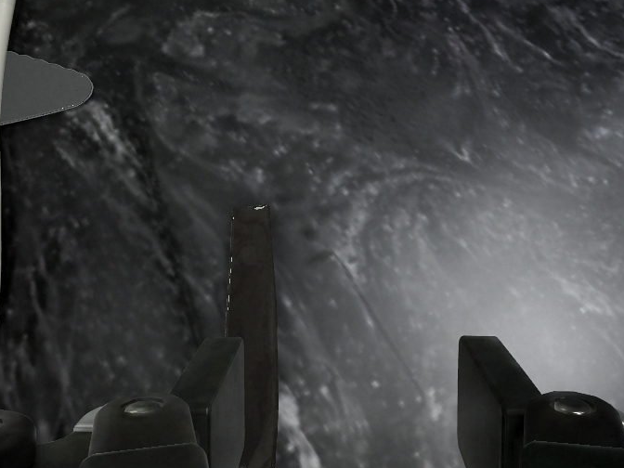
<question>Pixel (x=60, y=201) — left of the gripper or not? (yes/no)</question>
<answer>yes</answer>
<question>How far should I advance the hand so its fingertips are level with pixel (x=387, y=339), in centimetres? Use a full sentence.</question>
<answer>The axial distance from the jaws to pixel (x=387, y=339) is 14.9 cm.</answer>
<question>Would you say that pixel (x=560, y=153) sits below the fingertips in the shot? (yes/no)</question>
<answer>No.</answer>
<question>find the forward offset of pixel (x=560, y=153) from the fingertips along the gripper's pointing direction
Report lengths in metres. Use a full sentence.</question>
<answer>The along-axis distance from the fingertips to pixel (x=560, y=153) works out to 0.190 m.</answer>
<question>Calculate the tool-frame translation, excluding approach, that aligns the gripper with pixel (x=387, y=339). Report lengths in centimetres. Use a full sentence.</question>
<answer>Aligning the claw with pixel (x=387, y=339) in the gripper's frame takes 1.7 cm right and 3.4 cm down.</answer>
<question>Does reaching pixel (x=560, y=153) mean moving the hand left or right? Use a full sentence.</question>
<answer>With the gripper as reference, pixel (x=560, y=153) sits to the right.</answer>
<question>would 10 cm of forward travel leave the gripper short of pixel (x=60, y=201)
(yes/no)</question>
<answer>yes</answer>
